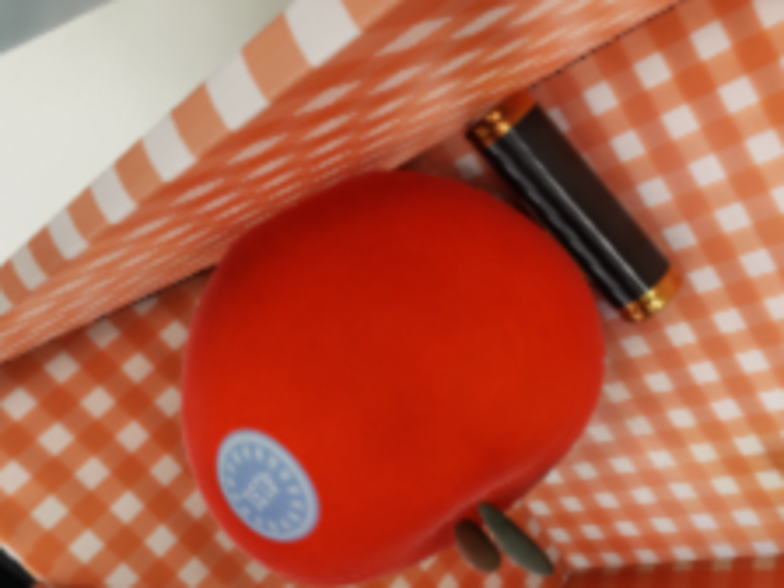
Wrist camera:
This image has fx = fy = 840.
Query: Measure the width of the red toy fruit from the image.
Result: 7.5 centimetres
Query: Tell me how far into the scene the red toy fruit sits, measured from the camera.
Result: 12.6 centimetres
Query: What is the distance between the camera and the battery?
Result: 14.9 centimetres
